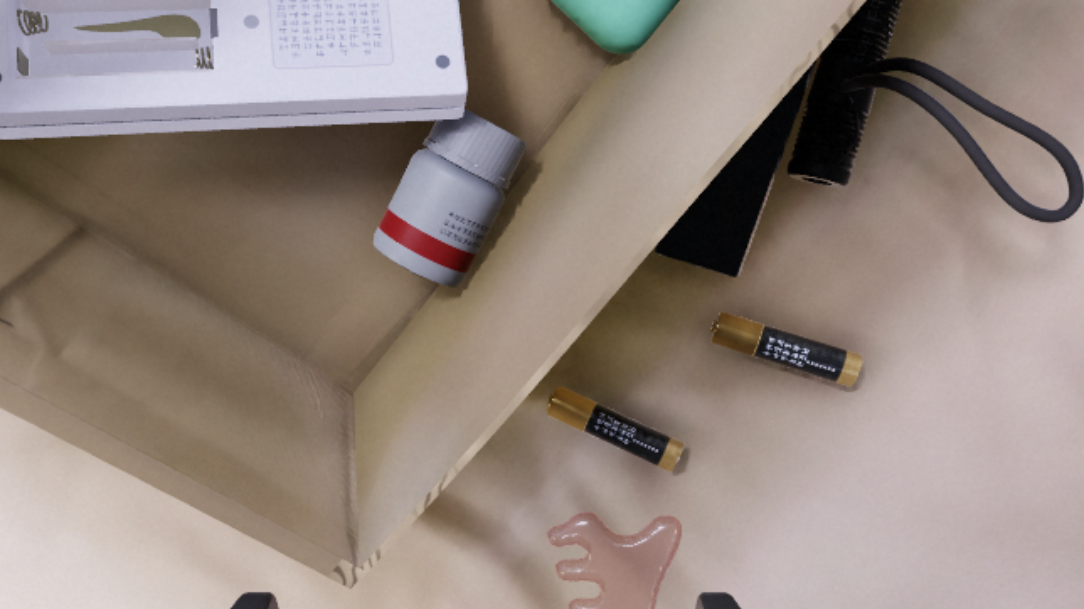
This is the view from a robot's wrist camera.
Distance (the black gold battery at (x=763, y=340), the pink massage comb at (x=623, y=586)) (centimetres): 8.9
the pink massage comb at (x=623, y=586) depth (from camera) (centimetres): 28.5
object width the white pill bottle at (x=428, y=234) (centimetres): 2.9
